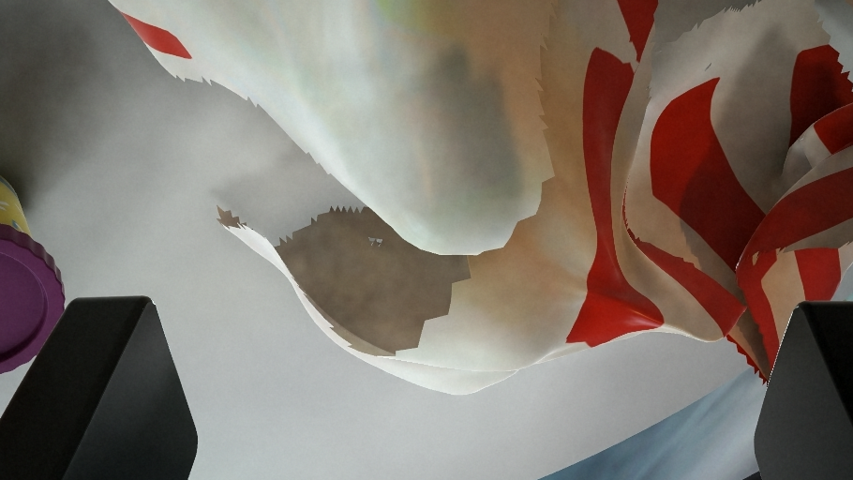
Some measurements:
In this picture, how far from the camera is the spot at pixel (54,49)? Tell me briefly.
Roughly 261 millimeters from the viewpoint.
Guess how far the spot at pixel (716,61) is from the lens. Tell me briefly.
The spot at pixel (716,61) sits about 354 millimeters away.
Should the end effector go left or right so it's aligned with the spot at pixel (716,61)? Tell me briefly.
Hmm, right.
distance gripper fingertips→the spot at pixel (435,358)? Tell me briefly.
I'd put it at 110 millimeters.
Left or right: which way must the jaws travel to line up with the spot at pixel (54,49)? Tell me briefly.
Going by the photo, left.
